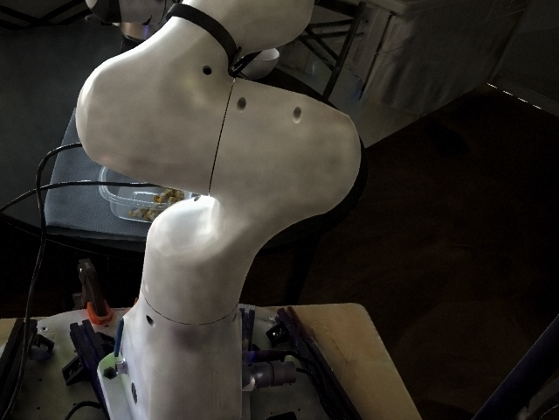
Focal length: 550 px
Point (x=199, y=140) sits 0.45 meters from the camera.
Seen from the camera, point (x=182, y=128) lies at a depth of 0.44 meters.
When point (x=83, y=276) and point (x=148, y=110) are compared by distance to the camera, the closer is point (x=148, y=110).
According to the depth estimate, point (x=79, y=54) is 1.49 meters from the camera.
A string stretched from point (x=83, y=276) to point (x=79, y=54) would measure 0.91 meters.
